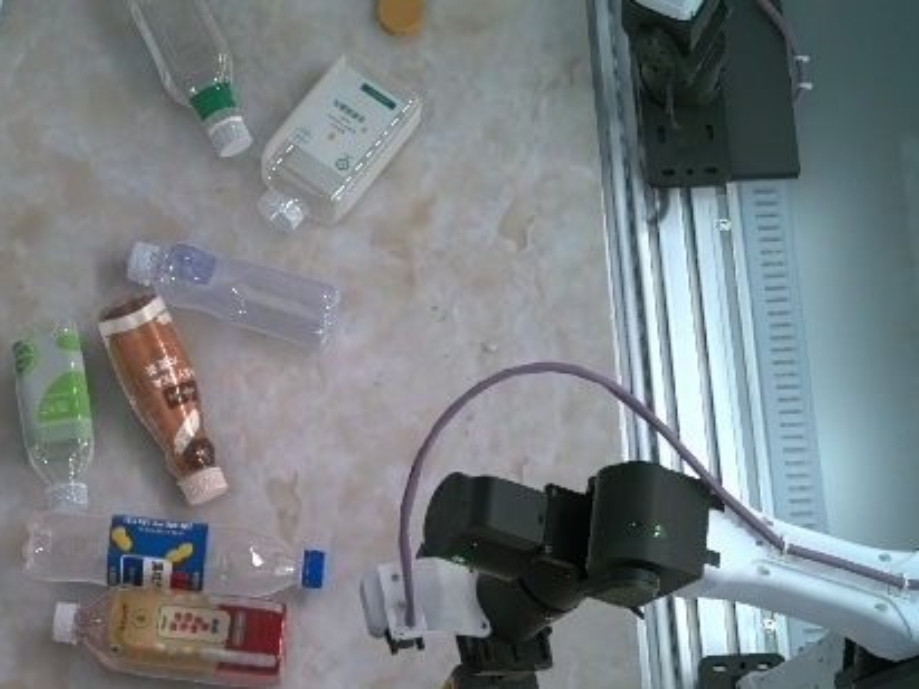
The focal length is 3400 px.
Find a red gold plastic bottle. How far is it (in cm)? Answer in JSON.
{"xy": [193, 620], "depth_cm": 264.1}
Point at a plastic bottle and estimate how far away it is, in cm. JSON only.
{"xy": [202, 562], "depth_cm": 266.5}
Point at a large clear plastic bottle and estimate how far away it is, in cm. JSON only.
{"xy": [338, 112], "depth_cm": 280.8}
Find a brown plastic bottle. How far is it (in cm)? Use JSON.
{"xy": [173, 408], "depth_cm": 271.9}
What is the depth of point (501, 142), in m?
2.855
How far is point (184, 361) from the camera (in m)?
2.734
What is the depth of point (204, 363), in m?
2.786
